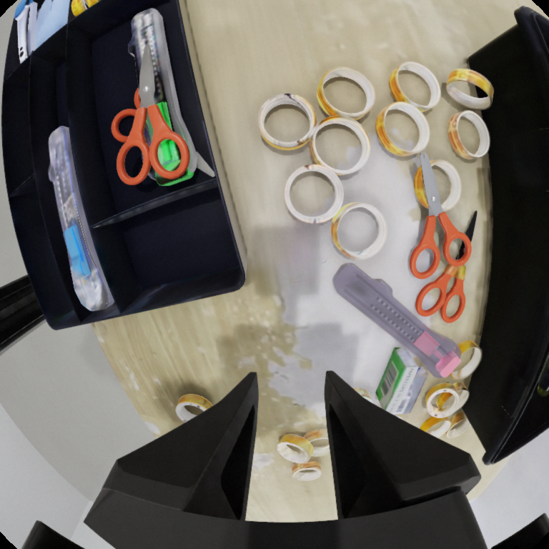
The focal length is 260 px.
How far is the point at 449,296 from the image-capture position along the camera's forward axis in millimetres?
173

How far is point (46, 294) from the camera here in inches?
6.26

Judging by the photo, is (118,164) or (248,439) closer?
(248,439)

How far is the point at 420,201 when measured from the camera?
154 millimetres

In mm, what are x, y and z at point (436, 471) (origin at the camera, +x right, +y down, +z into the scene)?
(30, 37, 32)

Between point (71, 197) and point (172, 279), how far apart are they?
0.316 feet

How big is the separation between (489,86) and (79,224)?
293 mm

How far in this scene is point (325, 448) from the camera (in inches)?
9.06

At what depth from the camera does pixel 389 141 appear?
0.444 ft

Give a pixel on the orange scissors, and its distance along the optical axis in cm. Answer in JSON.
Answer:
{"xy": [153, 109], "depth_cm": 11.8}

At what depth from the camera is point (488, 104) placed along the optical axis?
110mm

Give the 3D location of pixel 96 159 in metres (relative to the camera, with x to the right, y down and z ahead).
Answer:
(-0.126, -0.081, 0.141)

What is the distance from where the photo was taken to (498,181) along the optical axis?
0.449 feet

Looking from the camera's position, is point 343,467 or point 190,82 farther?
point 190,82

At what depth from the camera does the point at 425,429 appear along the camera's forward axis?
21.7 centimetres

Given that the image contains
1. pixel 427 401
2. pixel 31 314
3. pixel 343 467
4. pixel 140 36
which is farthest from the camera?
pixel 31 314

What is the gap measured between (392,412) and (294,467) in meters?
0.146

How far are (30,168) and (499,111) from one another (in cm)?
38.0
